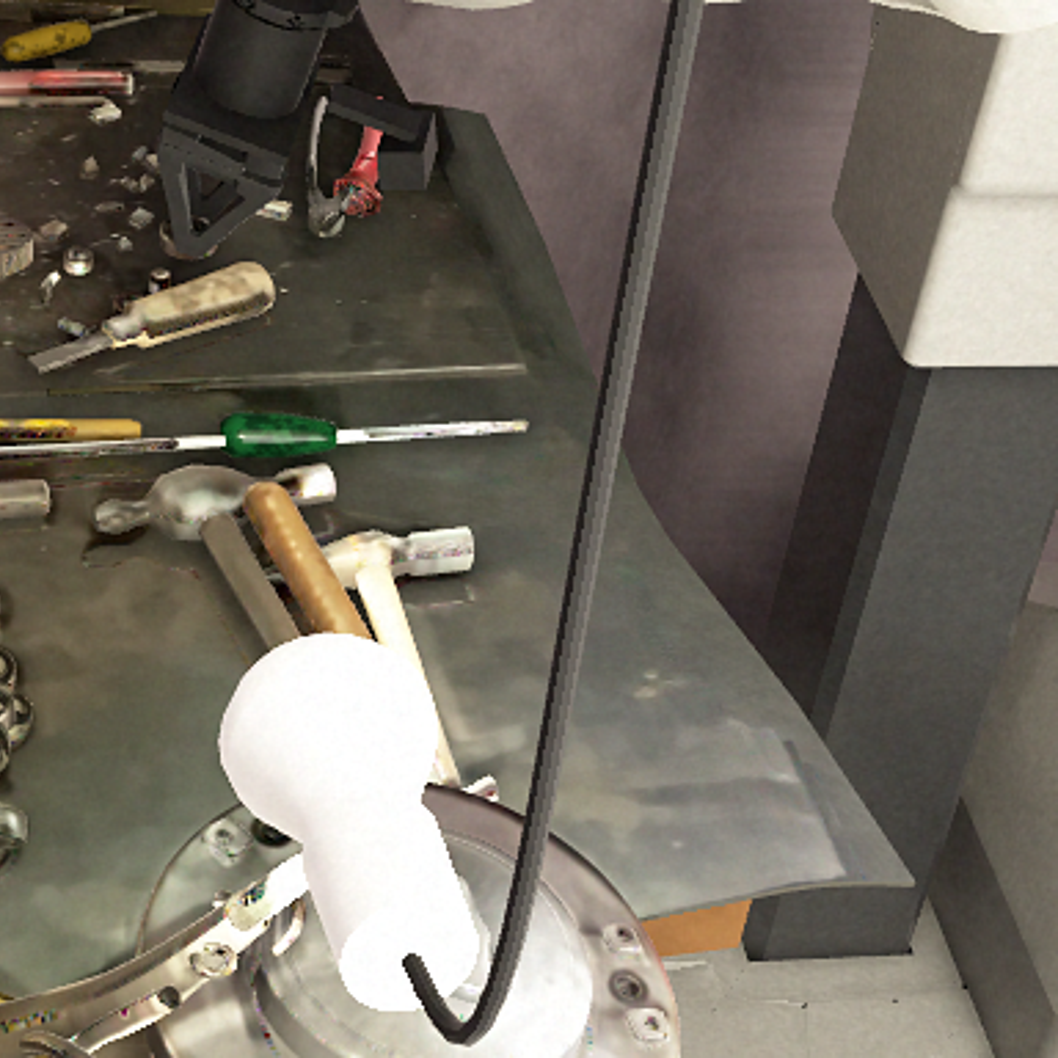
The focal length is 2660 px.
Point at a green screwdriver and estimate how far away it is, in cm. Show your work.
Position in the image: (260, 436)
Edges: (218, 433), (476, 433)
Apparent size = 476 - 218 = 258 px
Physical size ≈ 13.5 cm
Distance = focal length * physical size / apparent size = 2660 * 13.5 / 258 = 139.2 cm
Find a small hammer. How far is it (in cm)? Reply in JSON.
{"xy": [287, 541], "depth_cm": 124.2}
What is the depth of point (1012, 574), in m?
1.657
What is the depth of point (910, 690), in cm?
171.2
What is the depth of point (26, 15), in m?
1.658
